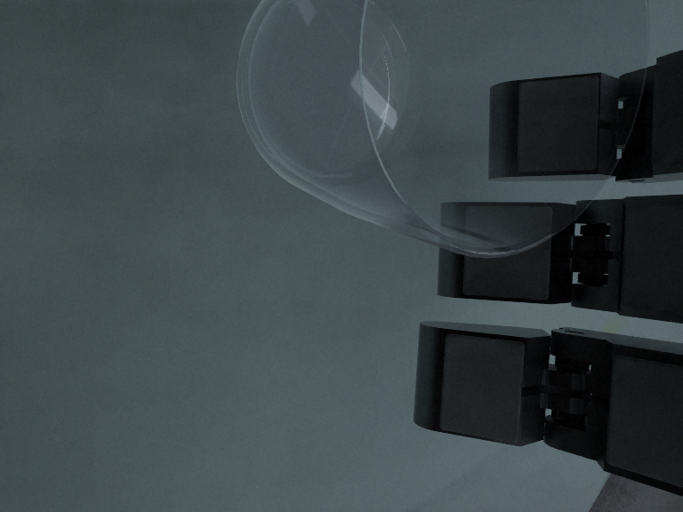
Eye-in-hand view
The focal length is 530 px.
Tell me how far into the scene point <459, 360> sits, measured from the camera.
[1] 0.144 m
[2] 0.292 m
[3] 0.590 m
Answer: [1]
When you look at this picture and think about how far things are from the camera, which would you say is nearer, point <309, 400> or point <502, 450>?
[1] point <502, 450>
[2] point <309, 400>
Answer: [2]
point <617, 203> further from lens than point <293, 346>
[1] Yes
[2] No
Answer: [2]
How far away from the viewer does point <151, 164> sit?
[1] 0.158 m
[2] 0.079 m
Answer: [1]
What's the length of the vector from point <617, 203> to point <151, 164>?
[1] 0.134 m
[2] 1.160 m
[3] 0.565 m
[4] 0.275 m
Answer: [1]
